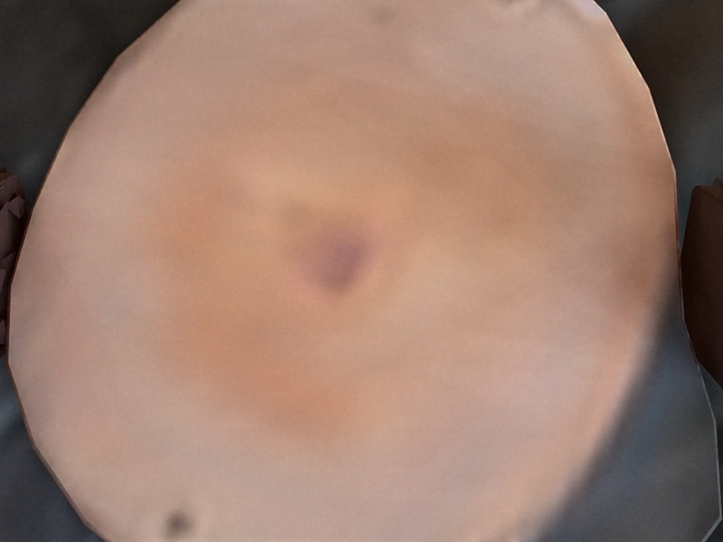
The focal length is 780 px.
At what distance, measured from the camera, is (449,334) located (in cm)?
8.9

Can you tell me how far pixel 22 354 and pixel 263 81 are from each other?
43mm

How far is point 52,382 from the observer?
88 millimetres

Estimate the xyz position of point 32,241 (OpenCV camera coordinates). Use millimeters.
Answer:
(-39, -4, 91)

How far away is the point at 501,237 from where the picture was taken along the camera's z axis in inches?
3.62

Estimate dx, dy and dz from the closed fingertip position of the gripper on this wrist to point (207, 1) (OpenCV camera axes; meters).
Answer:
(-0.019, -0.032, 0.000)

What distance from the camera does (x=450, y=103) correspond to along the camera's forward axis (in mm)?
96

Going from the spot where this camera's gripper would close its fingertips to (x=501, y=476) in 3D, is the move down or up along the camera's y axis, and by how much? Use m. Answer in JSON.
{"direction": "down", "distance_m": 0.025}

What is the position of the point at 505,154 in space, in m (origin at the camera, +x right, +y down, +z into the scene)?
(0.018, -0.014, 0.094)

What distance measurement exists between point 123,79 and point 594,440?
7.0 centimetres

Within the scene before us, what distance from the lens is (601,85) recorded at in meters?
0.097

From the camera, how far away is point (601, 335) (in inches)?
3.52

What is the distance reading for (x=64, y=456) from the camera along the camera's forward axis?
0.086 metres

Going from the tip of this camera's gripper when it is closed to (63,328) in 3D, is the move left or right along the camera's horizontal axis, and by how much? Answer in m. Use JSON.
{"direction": "left", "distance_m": 0.034}

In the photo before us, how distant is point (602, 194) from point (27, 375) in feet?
0.230

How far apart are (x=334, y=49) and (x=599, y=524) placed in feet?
0.210

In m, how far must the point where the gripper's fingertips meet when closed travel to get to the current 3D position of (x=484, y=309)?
0.018

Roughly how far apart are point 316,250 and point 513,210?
2.4 centimetres

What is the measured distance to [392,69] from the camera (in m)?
0.097

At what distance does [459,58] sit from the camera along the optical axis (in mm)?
97

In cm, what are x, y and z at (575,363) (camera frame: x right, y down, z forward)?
(2.4, 1.1, 8.9)
